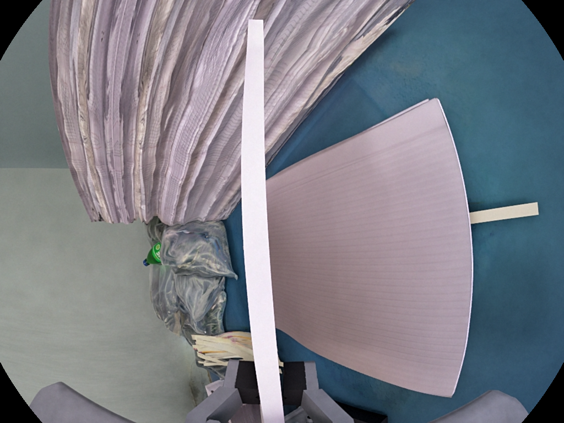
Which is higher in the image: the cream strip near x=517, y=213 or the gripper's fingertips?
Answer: The cream strip near x=517, y=213.
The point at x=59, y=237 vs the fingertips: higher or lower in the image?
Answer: Higher.
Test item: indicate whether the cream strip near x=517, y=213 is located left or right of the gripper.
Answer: Right.
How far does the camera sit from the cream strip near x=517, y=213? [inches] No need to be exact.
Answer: 4 inches.
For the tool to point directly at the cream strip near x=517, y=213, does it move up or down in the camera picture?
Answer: Up.
